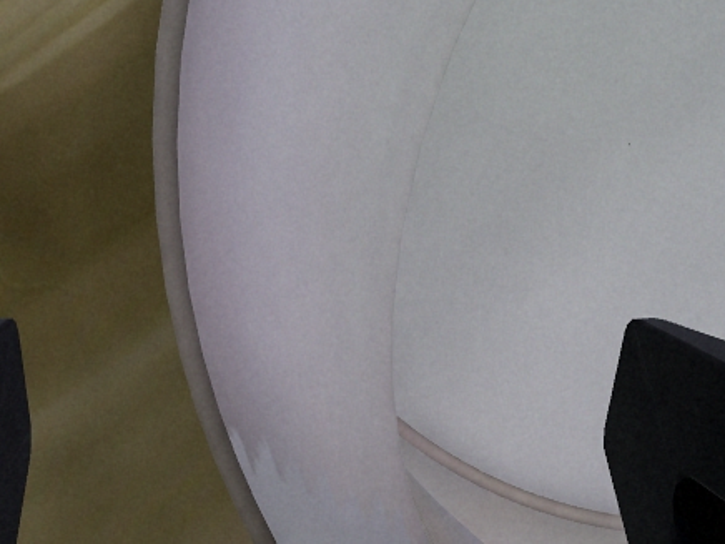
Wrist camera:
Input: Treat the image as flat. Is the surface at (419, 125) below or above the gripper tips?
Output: above
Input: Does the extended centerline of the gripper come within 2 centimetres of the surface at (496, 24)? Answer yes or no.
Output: no
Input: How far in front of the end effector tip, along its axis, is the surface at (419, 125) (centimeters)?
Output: 2.4
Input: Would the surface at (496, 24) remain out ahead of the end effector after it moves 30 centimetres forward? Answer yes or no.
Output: no
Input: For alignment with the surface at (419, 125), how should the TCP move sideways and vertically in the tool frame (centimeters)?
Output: right: 1.1 and up: 1.5
